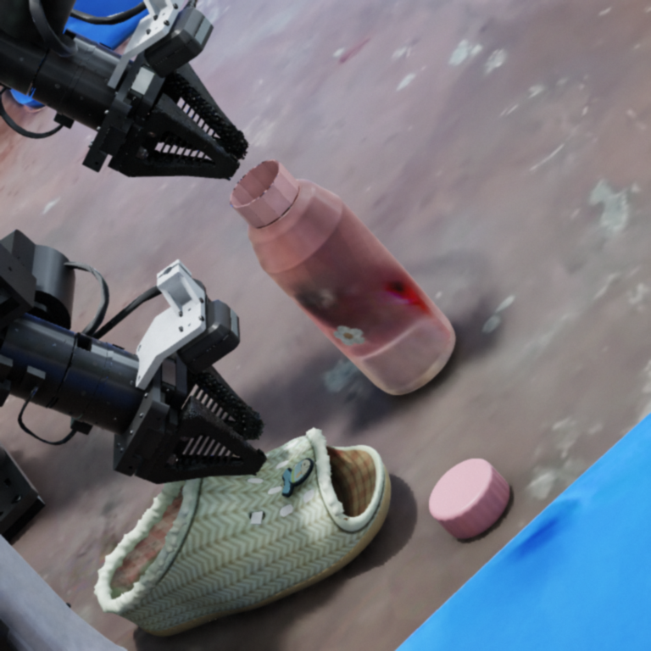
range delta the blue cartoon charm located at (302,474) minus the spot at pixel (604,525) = 0.66m
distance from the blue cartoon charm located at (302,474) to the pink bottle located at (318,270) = 0.15m
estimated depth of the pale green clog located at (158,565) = 1.82m
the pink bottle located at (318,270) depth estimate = 1.83m
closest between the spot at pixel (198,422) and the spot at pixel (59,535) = the spot at pixel (198,422)
